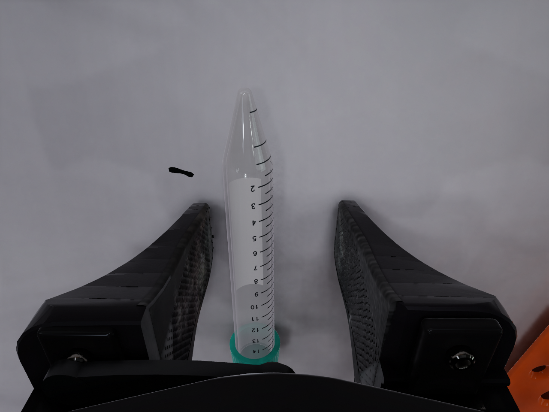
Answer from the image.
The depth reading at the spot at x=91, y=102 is 12.5cm.
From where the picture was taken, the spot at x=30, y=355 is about 7.8cm away.
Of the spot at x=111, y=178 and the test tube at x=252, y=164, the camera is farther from the spot at x=111, y=178.
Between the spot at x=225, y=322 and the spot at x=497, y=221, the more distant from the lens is the spot at x=225, y=322.
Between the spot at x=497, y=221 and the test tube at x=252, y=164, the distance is 9.6cm.
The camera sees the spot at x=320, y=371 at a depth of 20.4cm.
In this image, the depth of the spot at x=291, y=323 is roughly 18.3cm.
